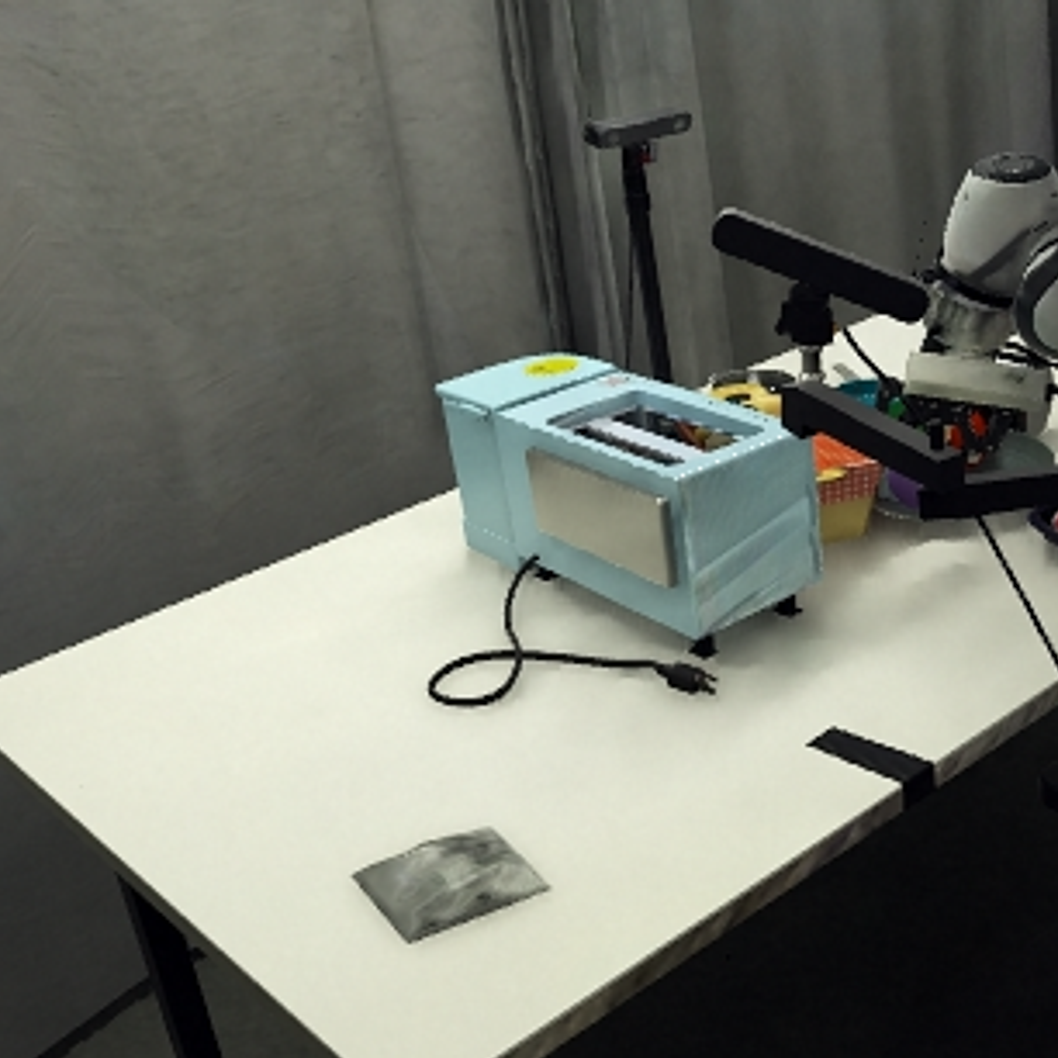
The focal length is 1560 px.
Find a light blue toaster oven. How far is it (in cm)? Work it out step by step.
Position in the image: (579, 454)
Edges: (581, 583), (674, 387)
Apparent size = √((674 − 581)² + (583 − 387)²) = 217 px
True size ≈ 23.8 cm
Distance = focal length × true size / apparent size = 1560 × 23.8 / 217 = 171.1 cm
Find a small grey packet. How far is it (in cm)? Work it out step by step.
Position in the image: (437, 869)
Edges: (376, 909), (518, 854)
Apparent size = √((518 − 376)² + (909 − 854)²) = 152 px
True size ≈ 12.4 cm
Distance = focal length × true size / apparent size = 1560 × 12.4 / 152 = 127.3 cm
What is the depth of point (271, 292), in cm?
229.7
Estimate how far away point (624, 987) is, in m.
1.171
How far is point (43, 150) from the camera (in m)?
2.016
